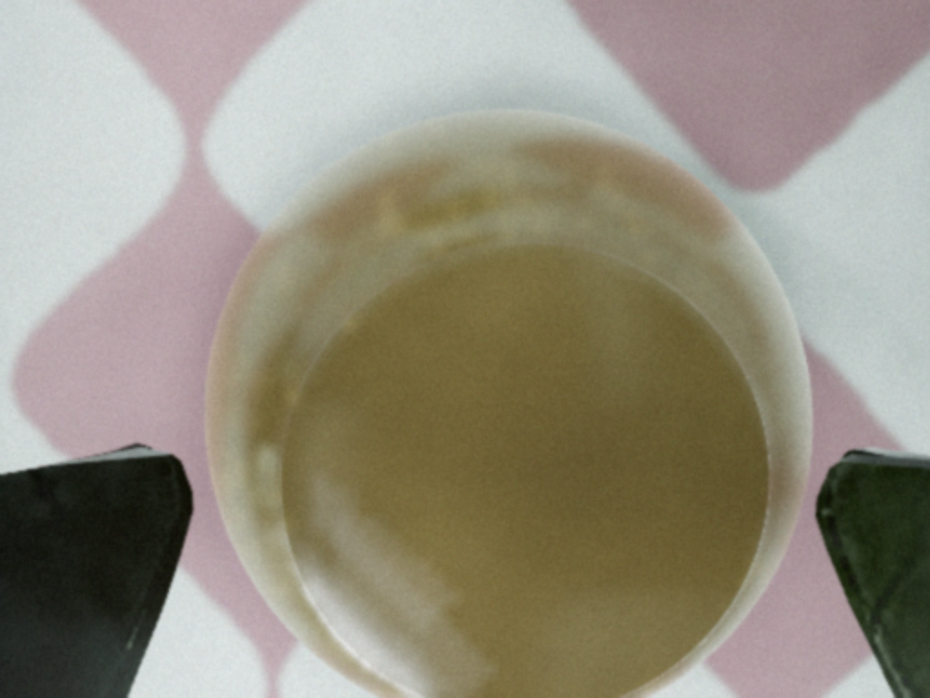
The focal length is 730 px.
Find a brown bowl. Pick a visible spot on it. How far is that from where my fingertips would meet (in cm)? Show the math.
Where the fingertips would meet: pixel (499, 441), depth ≈ 9.4 cm
Brown bowl: pixel (494, 297), depth ≈ 9.5 cm
Forward = object depth - fingertip depth = 9.5 - 9.4 = 0.1 cm
Right of the fingertips ≈ -0.1 cm
Down from the fingertips ≈ -1.9 cm
Distance = √(forward² + right² + down²) = √(0.1² + (-0.1)² + (-1.9)²) = 1.9 cm
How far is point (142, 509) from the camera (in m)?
0.086
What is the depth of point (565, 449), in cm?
9.7
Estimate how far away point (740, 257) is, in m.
0.111
